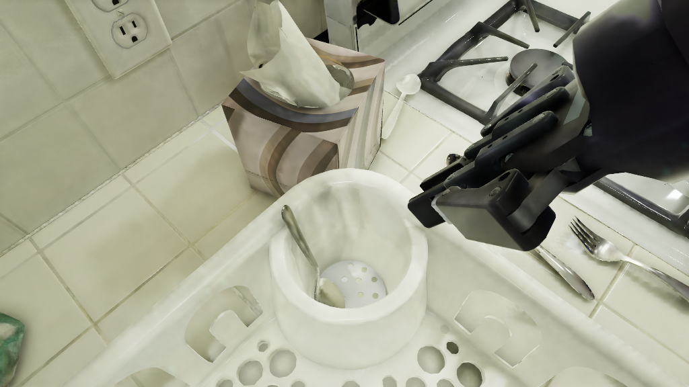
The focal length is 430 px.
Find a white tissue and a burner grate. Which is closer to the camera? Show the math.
White tissue: pixel (293, 79), depth ~ 33.3 cm
Burner grate: pixel (607, 185), depth ~ 46.9 cm
Depths: 33.3 < 46.9
Answer: white tissue
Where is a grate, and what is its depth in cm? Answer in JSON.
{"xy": [466, 41], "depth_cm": 61.2}
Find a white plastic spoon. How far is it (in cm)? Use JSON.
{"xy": [407, 85], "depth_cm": 57.0}
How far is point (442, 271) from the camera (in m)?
0.34
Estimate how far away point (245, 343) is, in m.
0.37
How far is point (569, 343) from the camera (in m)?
0.28
